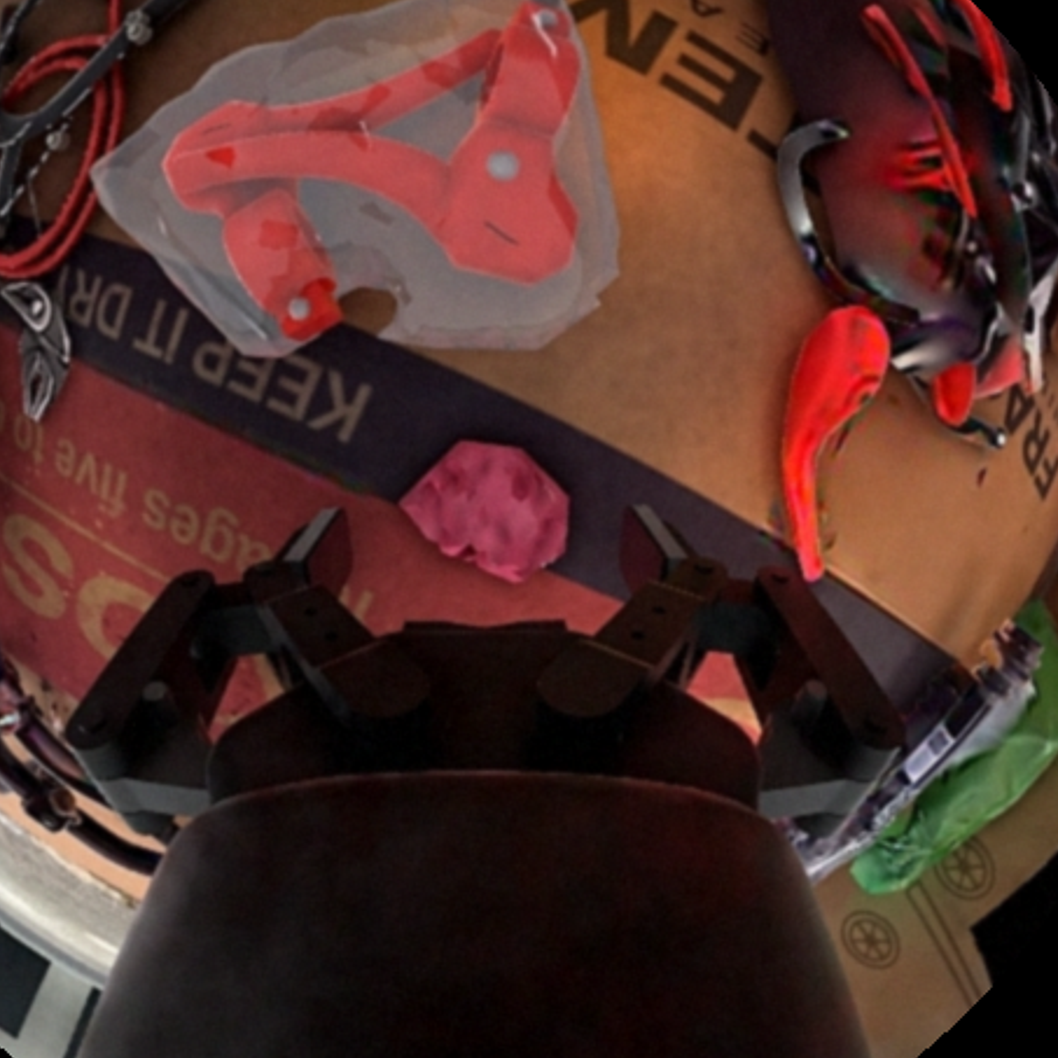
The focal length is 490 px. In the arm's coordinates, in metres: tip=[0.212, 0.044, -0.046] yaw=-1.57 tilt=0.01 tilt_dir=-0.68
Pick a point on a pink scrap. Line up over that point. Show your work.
Pink scrap: pixel (475, 493)
Spot straight below the gripper: (485, 511)
Error right in the picture ≈ -0.004 m
Error up in the picture ≈ 0.006 m
Picture right, in the arm's axes = (cos(yaw), sin(yaw)) = (cos(-1.57), sin(-1.57)) = (0.001, -1.000)
Picture up, in the arm's axes = (-sin(yaw), cos(yaw)) = (1.000, 0.001)
Move = error right × picture right + error up × picture up = -0.004 × (0.001, -1.000) + 0.006 × (1.000, 0.001) = (0.006, 0.004) m
Target = tip + move = (0.212, 0.044) + (0.006, 0.004) = (0.218, 0.048) m
Distance to move = √(0.006² + 0.004²) = 0.007 m
Lined up before moving (within 0.02 m)? 0.007 < 0.02, so yes
